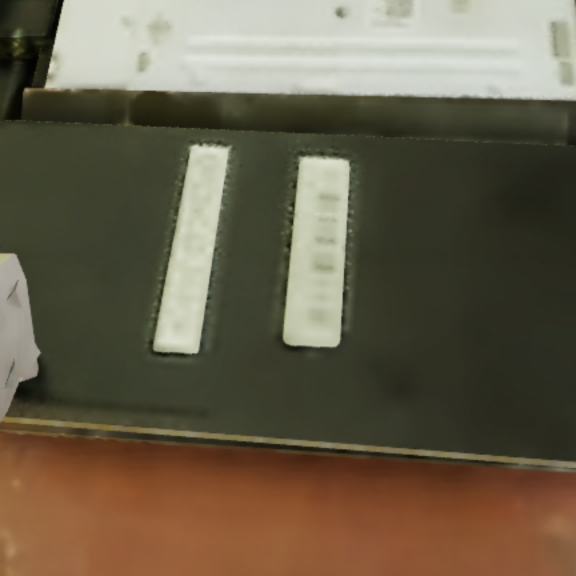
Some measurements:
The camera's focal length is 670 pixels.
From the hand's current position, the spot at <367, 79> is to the right.
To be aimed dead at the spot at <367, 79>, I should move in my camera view up.
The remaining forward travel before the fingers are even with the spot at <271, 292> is 2.1 in.
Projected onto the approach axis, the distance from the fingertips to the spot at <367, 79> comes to 4.0 in.
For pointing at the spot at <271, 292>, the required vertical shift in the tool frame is down.
